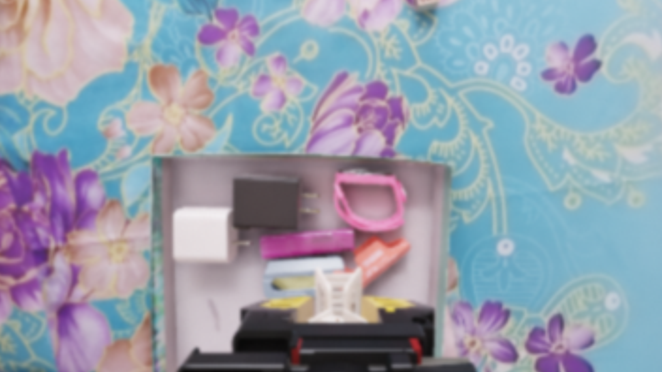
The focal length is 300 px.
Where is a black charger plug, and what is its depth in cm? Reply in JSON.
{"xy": [284, 209], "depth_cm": 23.3}
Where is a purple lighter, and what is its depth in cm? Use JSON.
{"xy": [326, 243], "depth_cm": 25.4}
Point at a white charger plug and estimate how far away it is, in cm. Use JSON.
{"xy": [194, 237], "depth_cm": 23.5}
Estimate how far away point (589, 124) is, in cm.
25.0
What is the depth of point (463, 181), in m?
0.263
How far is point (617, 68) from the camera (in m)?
0.244
